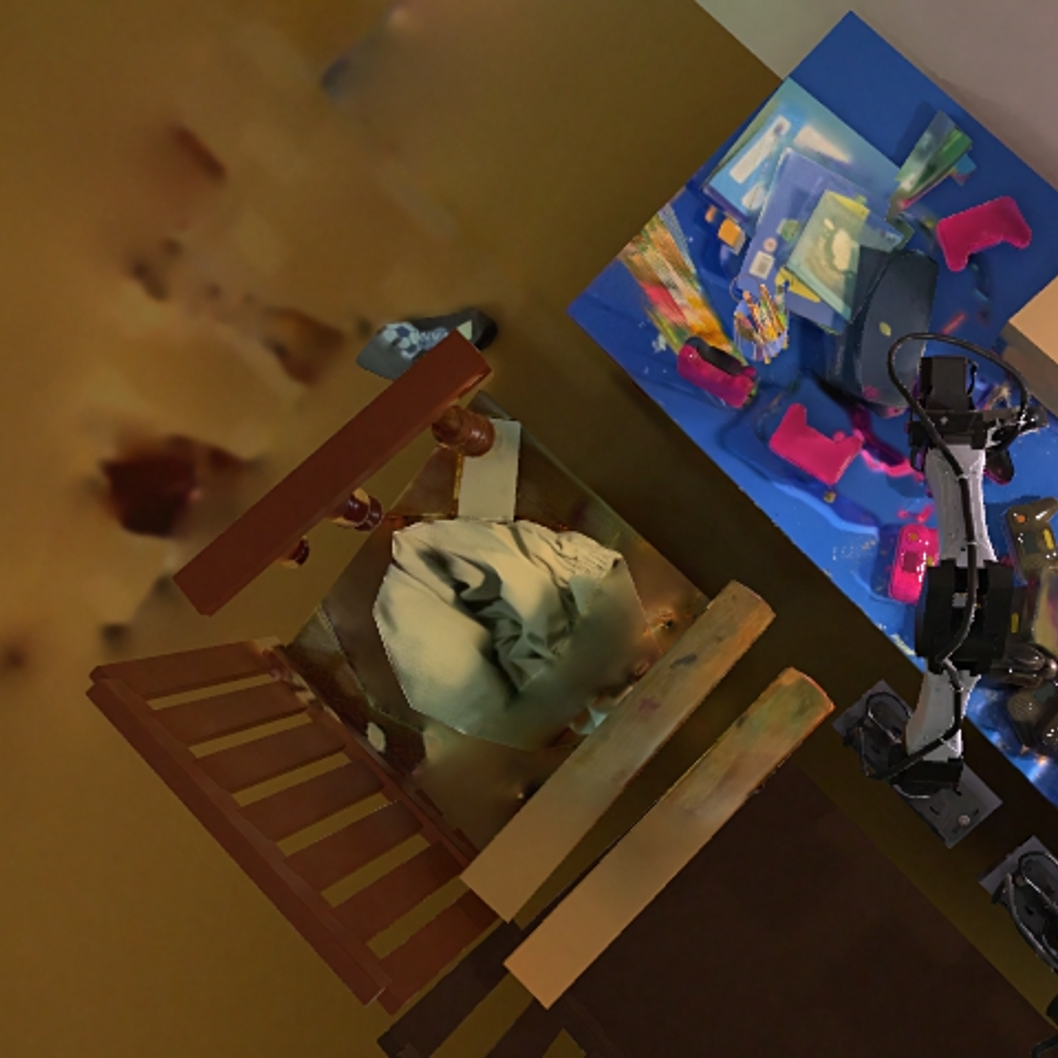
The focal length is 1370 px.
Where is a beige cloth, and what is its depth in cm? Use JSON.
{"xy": [463, 622], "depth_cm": 216.9}
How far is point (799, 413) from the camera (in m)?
1.941
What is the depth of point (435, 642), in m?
2.163
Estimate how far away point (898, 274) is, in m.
1.937
